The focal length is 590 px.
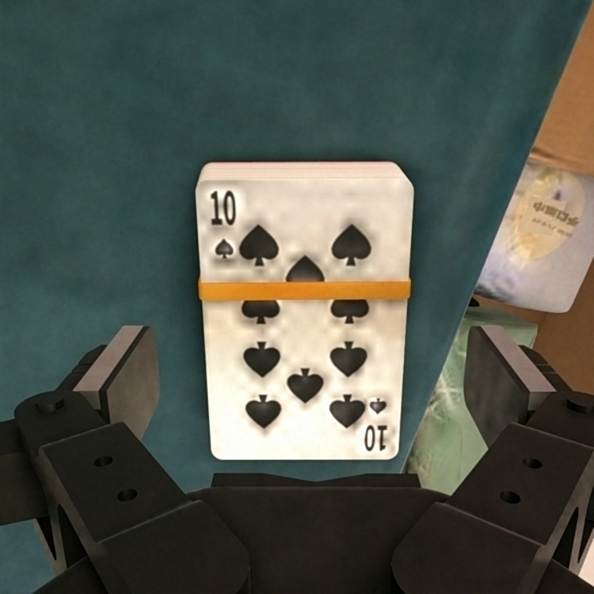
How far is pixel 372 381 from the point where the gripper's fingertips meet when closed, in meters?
0.028

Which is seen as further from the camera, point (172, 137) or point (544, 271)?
point (544, 271)

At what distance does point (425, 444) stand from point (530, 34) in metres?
0.502

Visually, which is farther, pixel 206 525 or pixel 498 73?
pixel 498 73

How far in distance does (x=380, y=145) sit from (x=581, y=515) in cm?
11.3

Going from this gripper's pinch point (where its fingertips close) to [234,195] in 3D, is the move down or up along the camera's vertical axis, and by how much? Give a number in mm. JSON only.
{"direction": "up", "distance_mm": 42}

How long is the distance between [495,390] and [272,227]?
0.230 ft

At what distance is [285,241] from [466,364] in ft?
0.187

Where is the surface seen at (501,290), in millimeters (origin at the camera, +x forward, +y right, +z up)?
(522, 180, 6)

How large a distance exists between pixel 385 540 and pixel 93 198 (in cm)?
13.6

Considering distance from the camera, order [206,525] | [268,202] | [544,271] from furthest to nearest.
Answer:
1. [544,271]
2. [268,202]
3. [206,525]

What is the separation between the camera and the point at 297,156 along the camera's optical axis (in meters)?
0.170

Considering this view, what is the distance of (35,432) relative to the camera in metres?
0.098

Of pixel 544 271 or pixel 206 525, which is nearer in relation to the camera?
pixel 206 525

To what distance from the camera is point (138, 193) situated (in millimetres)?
174

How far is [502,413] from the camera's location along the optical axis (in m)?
0.123

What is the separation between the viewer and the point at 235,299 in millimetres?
165

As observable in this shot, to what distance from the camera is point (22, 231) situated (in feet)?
0.584

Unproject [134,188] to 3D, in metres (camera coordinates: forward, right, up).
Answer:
(0.173, -0.047, 0.032)

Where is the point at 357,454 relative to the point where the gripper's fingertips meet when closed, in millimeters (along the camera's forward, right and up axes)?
(27, 15, -33)

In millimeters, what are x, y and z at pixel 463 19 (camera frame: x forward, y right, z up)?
(158, 44, 74)

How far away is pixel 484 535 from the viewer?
6.4 centimetres

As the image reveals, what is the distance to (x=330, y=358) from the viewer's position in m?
0.172

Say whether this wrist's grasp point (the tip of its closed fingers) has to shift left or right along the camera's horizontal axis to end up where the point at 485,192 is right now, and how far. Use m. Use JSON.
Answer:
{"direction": "right", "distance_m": 0.051}

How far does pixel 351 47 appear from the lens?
0.526 feet

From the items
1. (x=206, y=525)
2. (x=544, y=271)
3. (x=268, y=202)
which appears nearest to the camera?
(x=206, y=525)

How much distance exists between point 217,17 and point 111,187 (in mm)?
56
